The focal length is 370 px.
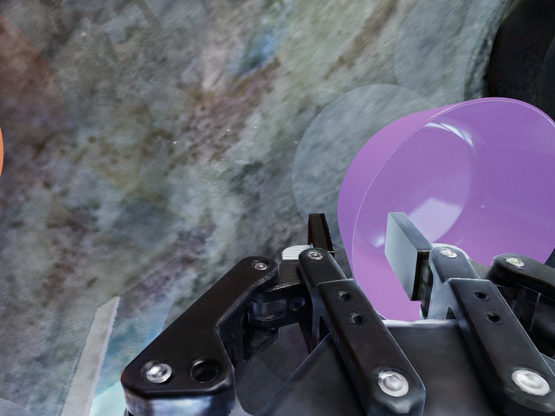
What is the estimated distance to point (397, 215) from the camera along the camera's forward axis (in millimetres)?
160

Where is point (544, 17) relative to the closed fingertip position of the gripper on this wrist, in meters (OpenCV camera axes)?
(0.094, -0.103, 0.009)

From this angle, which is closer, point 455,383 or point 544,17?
point 455,383

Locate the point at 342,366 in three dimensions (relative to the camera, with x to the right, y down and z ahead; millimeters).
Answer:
(14, 35, 82)

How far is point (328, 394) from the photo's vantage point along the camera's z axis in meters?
0.07

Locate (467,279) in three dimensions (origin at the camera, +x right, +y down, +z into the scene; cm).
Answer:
(5.2, 1.9, 10.2)

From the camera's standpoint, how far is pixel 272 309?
12.1 centimetres

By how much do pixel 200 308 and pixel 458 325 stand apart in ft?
0.22

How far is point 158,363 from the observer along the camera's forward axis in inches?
3.17

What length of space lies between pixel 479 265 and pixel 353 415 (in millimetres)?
81

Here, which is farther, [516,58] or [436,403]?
[516,58]

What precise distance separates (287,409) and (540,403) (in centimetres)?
4.5

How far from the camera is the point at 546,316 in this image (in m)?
0.11

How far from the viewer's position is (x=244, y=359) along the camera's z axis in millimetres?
111

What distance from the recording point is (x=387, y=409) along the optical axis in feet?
0.21

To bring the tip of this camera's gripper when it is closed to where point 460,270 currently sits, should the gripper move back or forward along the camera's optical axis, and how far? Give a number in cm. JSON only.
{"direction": "back", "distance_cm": 5.7}

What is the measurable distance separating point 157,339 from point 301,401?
0.119ft

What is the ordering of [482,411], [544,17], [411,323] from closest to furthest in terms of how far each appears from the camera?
[482,411] → [411,323] → [544,17]

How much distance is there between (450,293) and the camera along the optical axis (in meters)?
0.10

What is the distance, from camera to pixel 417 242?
137 millimetres

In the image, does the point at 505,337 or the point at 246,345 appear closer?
the point at 505,337

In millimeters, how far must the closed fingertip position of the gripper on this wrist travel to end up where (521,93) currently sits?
116

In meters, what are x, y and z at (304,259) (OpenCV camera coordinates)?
(0.009, 0.017, 0.121)

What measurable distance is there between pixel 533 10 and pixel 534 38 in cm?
1.4

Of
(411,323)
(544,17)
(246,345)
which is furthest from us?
(544,17)

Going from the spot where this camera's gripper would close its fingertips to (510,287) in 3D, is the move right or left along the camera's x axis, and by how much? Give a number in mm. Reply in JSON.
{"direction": "right", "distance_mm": 37}

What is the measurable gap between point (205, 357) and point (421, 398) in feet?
0.14
